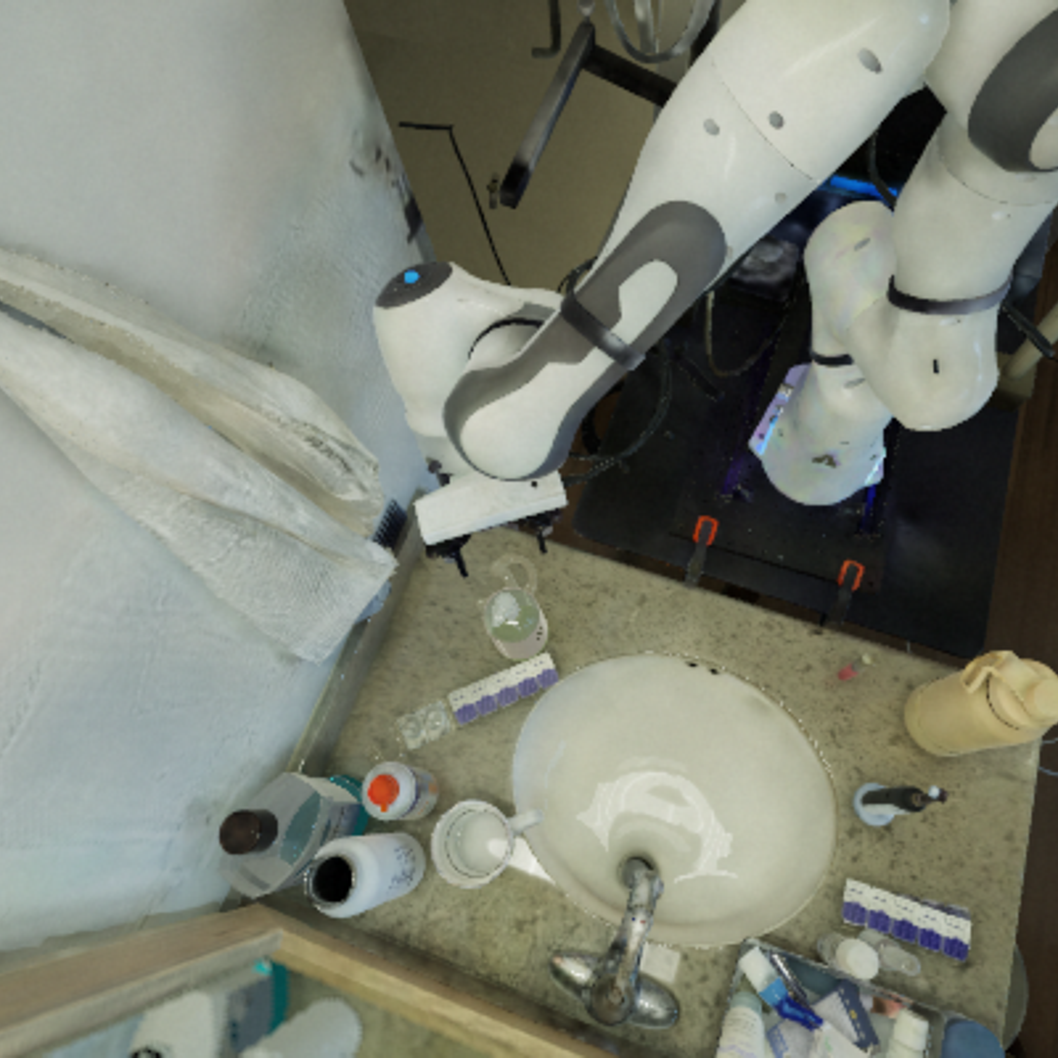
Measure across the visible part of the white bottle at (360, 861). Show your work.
Physical size: about 7.8 cm
Edge pixels: (350, 835), (378, 904)
Apparent size = sqrt((378 - 350)^2 + (904 - 835)^2) = 74 px
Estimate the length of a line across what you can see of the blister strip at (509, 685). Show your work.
Physical size: about 14.9 cm
Edge pixels: (452, 710), (555, 666)
Apparent size = sqrt((555 - 452)^2 + (710 - 666)^2) = 112 px
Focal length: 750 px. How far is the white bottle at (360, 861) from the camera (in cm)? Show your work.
Distance = focal length * physical size / apparent size = 750 * 7.8 / 74 = 79.1 cm
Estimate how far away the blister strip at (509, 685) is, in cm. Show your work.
Distance = focal length * physical size / apparent size = 750 * 14.9 / 112 = 99.8 cm
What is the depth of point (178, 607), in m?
0.630
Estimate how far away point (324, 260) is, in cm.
67.8
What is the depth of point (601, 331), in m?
0.494
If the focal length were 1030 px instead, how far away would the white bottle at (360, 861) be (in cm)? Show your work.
Distance = focal length * physical size / apparent size = 1030 * 7.8 / 74 = 108.6 cm
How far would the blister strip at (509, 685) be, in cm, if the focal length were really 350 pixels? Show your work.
Distance = focal length * physical size / apparent size = 350 * 14.9 / 112 = 46.6 cm
